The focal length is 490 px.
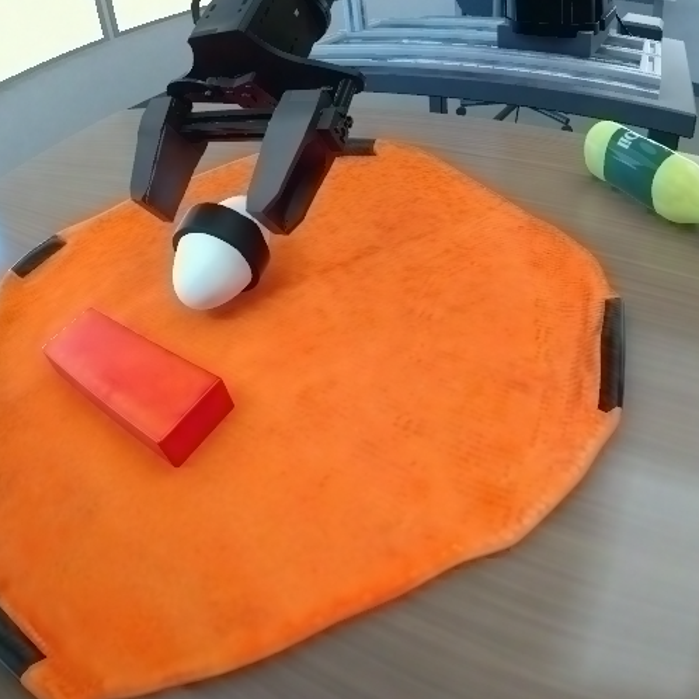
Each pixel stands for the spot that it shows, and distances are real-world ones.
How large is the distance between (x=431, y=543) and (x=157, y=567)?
2.91 inches

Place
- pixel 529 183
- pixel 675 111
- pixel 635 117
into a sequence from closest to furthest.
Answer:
1. pixel 529 183
2. pixel 675 111
3. pixel 635 117

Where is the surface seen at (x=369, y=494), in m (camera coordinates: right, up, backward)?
(0.005, -0.039, -0.130)

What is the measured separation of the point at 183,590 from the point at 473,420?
0.312 ft

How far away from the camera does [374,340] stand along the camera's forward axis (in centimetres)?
17.2

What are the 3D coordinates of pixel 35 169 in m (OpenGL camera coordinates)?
(-0.344, 0.185, -0.433)

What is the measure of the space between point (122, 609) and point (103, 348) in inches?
3.72

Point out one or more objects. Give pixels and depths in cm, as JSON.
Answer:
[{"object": "white egg", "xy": [209, 275], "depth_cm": 17.4}, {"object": "red block", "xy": [143, 407], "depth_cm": 14.4}]

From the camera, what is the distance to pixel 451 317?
0.574 feet

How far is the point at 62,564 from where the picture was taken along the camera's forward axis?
0.121 meters

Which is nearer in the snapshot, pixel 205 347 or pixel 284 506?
pixel 284 506

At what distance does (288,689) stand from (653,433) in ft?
0.405

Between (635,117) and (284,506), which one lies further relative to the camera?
(635,117)

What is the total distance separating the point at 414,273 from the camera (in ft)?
0.647

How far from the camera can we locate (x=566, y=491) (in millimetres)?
117

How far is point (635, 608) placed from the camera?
0.094 metres

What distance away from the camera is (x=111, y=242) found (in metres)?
0.260

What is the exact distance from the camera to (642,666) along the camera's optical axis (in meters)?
0.084
